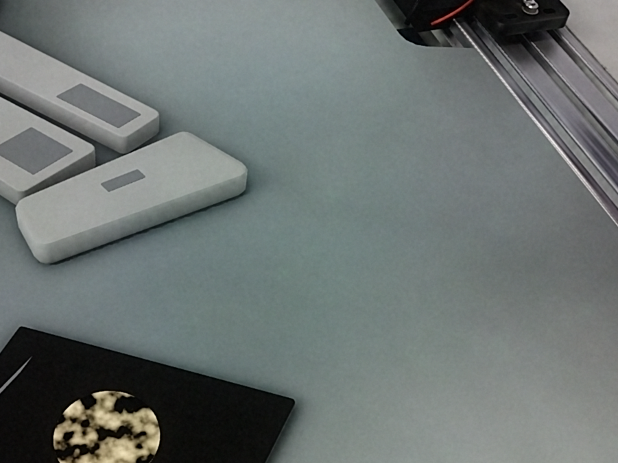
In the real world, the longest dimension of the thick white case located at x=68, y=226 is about 14 cm.
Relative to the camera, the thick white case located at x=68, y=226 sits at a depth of 52 cm.
